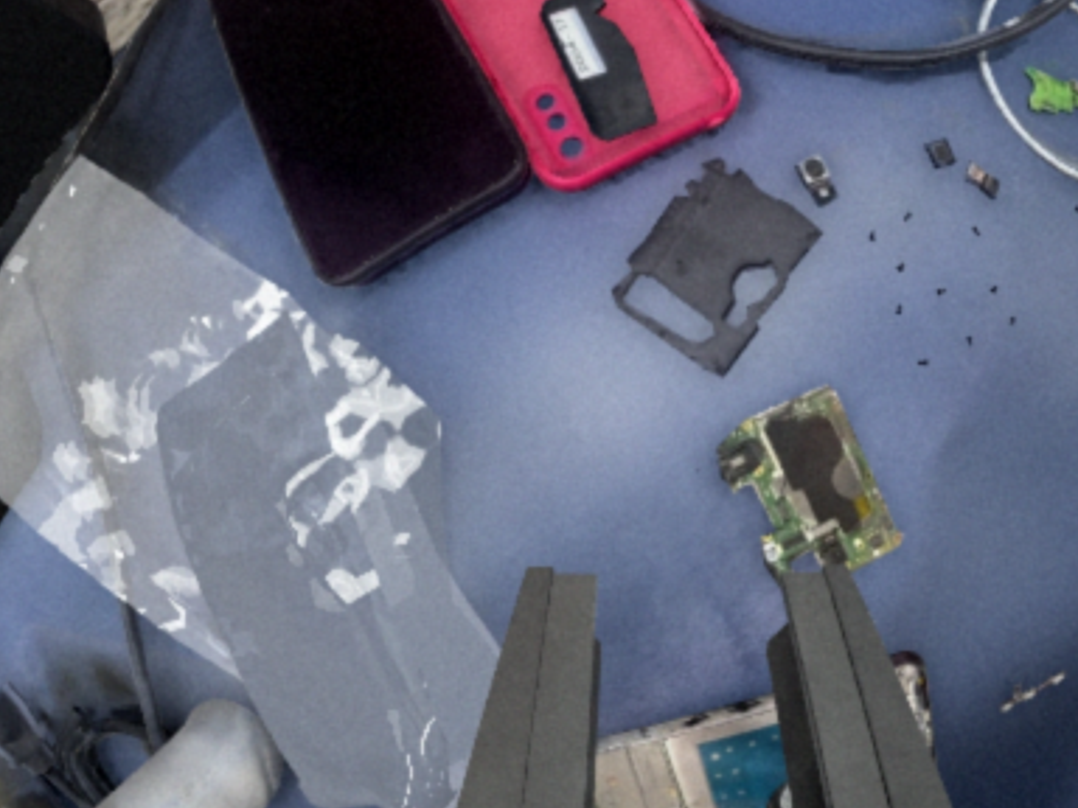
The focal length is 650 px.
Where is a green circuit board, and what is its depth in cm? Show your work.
Location: (798, 467)
Opposite edges: (766, 511), (867, 463)
Size in the image = sqrt((867 - 766)**2 + (511 - 463)**2) = 112 px
True size ~ 3.9 cm
Depth = focal length * true size / size in the image = 650 * 3.9 / 112 = 22.6 cm
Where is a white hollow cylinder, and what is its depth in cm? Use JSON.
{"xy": [225, 758], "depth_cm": 20.6}
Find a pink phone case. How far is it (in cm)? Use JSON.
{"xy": [663, 43], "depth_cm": 18.7}
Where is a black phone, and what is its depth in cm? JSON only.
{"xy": [343, 21], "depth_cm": 17.0}
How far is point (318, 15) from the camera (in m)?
0.169
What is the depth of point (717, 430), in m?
0.216
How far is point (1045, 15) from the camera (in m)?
0.153
